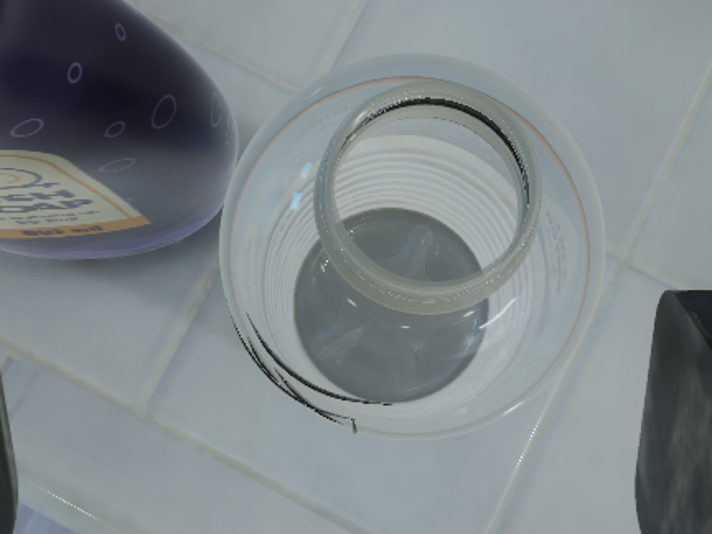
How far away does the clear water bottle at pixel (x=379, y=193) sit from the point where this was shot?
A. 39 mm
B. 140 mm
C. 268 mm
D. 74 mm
C.
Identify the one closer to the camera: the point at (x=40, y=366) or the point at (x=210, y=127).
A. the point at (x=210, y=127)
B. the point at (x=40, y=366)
A.
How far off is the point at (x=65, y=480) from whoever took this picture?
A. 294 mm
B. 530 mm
A.
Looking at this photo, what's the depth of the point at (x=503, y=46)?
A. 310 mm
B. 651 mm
A.
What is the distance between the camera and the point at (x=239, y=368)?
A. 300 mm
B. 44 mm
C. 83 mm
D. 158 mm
A.
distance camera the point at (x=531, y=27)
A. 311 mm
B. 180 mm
A.
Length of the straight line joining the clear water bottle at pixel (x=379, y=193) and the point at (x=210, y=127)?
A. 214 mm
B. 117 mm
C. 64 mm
C.
